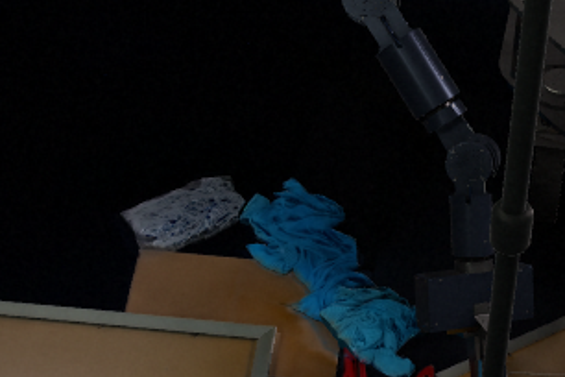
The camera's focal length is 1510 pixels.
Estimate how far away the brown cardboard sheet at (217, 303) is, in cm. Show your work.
Physical size ≈ 33.6 cm
Edges: (133, 275), (337, 344)
Apparent size = sqrt((337 - 133)^2 + (344 - 275)^2) = 215 px
Depth = focal length * physical size / apparent size = 1510 * 33.6 / 215 = 236.0 cm
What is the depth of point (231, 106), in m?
2.587
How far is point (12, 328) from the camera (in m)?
2.220
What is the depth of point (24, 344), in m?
2.199
